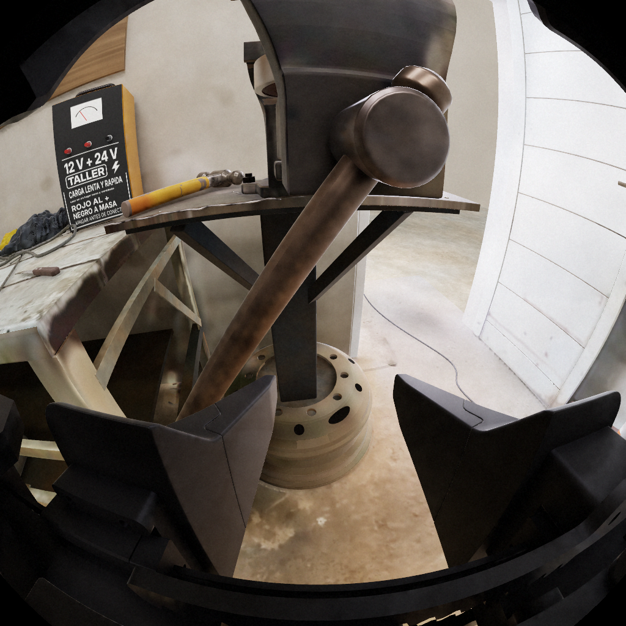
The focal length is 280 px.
Euclidean distance pixel (530,287) to the yellow handled hammer @ (147,199): 151 centimeters
pixel (622,255) camera distance: 57 centimeters
real distance pixel (605,303) to pixel (241,119): 153 centimeters
closer one (pixel (352,5), the yellow handled hammer @ (147,199)): pixel (352,5)
